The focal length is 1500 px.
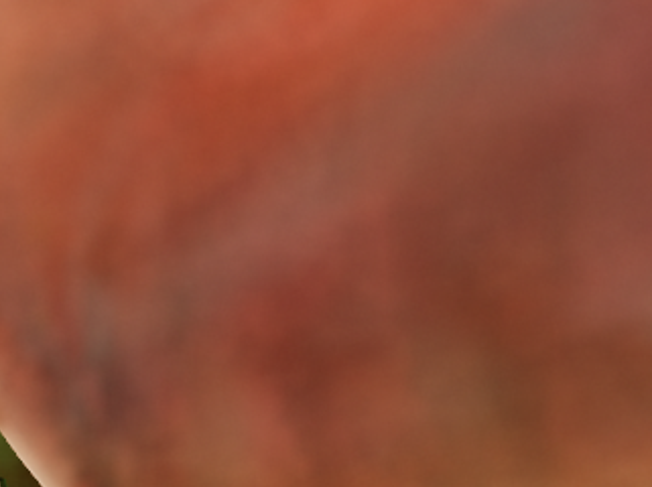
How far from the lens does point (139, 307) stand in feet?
0.154

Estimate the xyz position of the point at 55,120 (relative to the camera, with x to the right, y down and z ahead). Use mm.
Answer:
(-8, -4, 47)

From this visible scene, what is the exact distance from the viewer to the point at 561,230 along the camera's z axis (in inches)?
1.76

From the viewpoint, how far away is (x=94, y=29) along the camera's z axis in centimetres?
4.6

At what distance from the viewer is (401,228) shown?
0.146 ft

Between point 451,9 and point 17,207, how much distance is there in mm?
15

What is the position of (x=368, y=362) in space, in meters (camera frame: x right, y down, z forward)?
(0.001, 0.004, 0.046)

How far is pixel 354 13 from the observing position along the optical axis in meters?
0.043

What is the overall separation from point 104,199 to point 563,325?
14 mm

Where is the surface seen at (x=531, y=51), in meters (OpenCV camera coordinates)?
(0.006, -0.006, 0.043)

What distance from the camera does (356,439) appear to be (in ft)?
0.156

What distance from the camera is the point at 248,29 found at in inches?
1.74

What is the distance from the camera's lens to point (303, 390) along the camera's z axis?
0.047 metres

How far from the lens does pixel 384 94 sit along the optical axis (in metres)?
0.043
